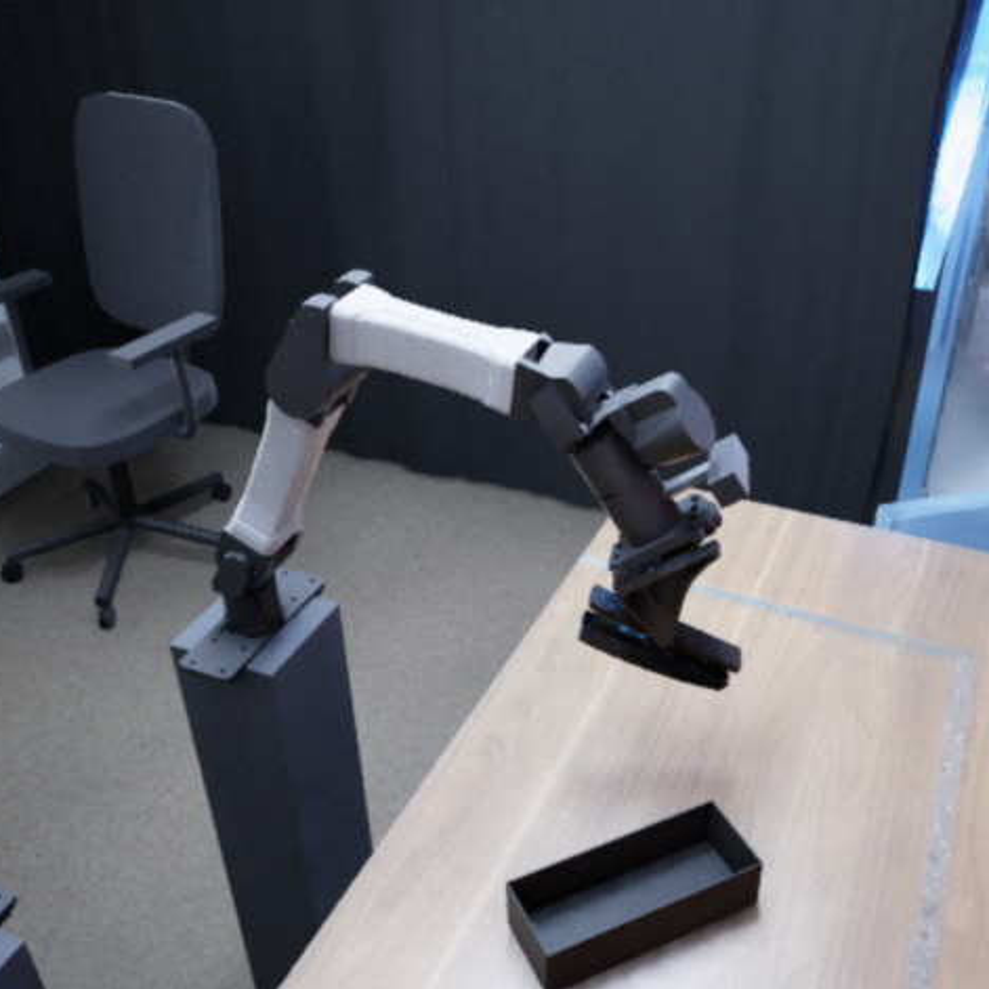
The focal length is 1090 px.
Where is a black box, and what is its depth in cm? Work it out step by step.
Location: (647, 866)
Endpoints: (518, 943), (746, 842)
Size in the image = sqrt((746 - 518)^2 + (943 - 842)^2) = 249 px
Real size ≈ 21.2 cm
Distance from the camera = focal length * real size / size in the image = 1090 * 21.2 / 249 = 92.8 cm
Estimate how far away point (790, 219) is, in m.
2.41
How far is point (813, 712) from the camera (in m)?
1.13
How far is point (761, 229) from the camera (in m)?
2.45
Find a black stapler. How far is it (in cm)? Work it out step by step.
Location: (616, 628)
Endpoints: (583, 611), (728, 674)
Size in the image = sqrt((728 - 583)^2 + (674 - 611)^2) = 158 px
Real size ≈ 14.8 cm
Distance from the camera = focal length * real size / size in the image = 1090 * 14.8 / 158 = 102.1 cm
